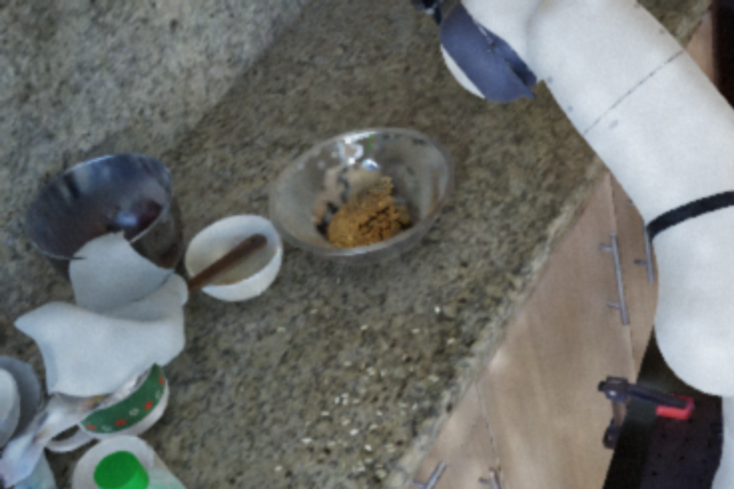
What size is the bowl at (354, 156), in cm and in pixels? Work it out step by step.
Physical span ≈ 24.1 cm
Opposite edges: (269, 196), (450, 196)
Span in pixels = 450 - 269 = 181 px
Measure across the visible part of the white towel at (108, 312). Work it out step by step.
Physical span ≈ 19.1 cm
Opposite edges: (39, 349), (178, 275)
Span in pixels = sqrt((178 - 39)^2 + (349 - 275)^2) = 157 px
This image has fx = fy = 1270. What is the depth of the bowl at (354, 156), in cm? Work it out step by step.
Depth = focal length * physical span / span in pixels = 1270 * 24.1 / 181 = 169.1 cm
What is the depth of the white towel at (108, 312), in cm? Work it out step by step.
Depth = focal length * physical span / span in pixels = 1270 * 19.1 / 157 = 154.5 cm
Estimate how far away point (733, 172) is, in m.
1.011
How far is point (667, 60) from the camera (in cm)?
101.6
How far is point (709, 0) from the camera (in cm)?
192.4
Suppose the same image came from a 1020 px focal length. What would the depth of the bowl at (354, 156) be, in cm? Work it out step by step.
Depth = focal length * physical span / span in pixels = 1020 * 24.1 / 181 = 135.8 cm
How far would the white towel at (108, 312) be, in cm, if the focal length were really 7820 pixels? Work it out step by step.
Depth = focal length * physical span / span in pixels = 7820 * 19.1 / 157 = 951.4 cm
